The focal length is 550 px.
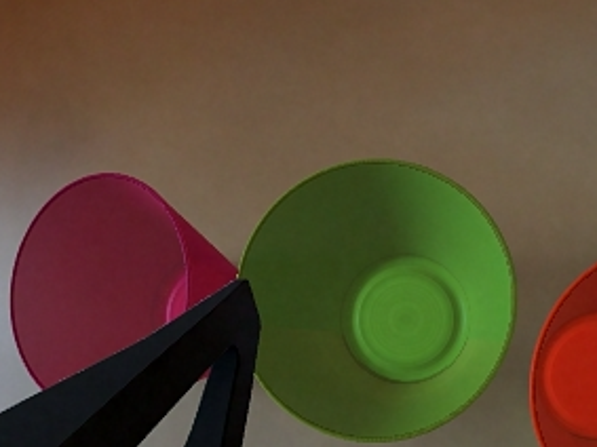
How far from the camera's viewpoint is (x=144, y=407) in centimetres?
7.9

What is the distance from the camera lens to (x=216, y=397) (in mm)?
110

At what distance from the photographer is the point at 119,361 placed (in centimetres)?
8.3

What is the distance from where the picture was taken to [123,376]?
0.256 ft

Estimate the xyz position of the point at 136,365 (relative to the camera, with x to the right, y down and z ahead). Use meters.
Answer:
(-0.026, 0.021, 0.081)

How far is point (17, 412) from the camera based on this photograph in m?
0.07

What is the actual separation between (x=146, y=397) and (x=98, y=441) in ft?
0.04

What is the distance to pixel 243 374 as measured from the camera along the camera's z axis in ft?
0.38

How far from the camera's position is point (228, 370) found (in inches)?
4.42

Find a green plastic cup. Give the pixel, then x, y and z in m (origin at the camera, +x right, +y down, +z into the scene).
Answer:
(382, 346), at (0.034, 0.051, 0.222)

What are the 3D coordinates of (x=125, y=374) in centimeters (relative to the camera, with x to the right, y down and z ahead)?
(-2.7, 2.2, 7.9)

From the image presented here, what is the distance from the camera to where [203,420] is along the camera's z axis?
0.352 ft
